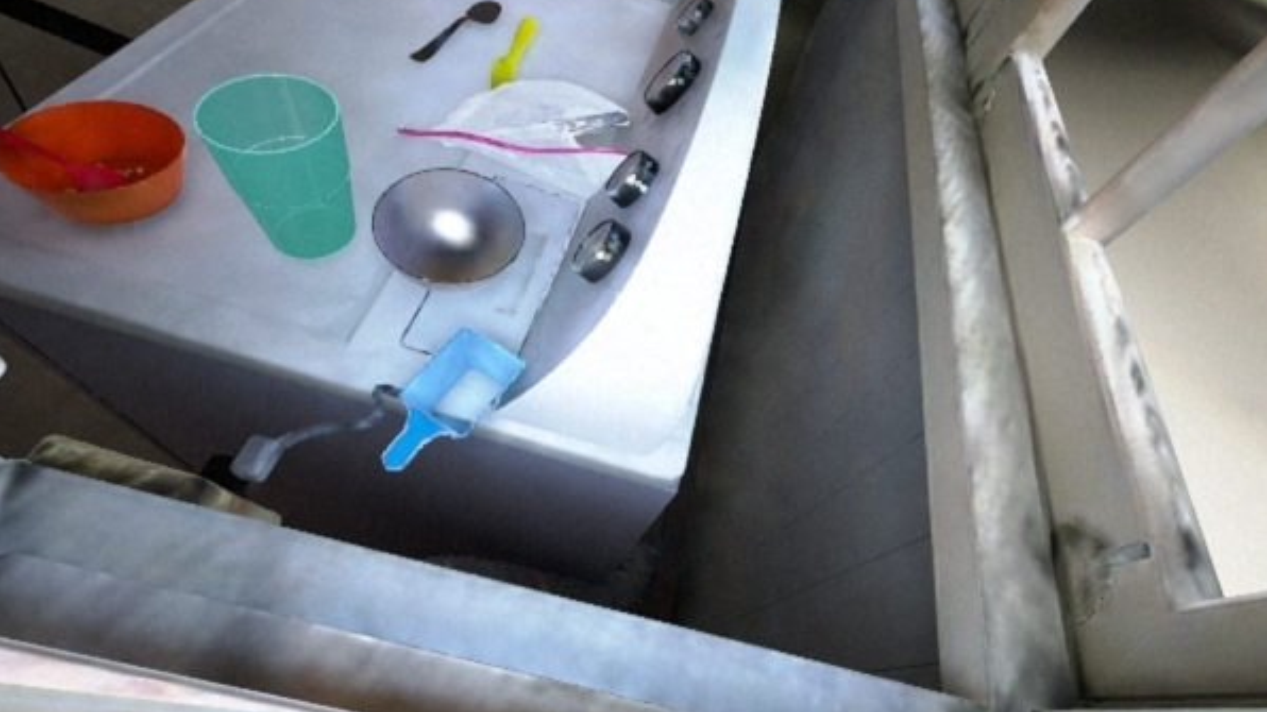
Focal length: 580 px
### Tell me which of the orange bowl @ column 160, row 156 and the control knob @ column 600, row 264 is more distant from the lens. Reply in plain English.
The orange bowl is the farther one.

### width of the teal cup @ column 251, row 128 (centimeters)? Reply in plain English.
8.9 centimetres

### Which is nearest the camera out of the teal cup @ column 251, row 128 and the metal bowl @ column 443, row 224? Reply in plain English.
That's the teal cup.

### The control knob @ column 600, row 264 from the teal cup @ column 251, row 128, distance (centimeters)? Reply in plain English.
My estimate is 30.5 centimetres.

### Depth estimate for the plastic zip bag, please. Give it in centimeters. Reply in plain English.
That's 60.9 centimetres.

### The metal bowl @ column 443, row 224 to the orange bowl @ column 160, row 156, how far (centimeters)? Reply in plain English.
Close to 25.8 centimetres.

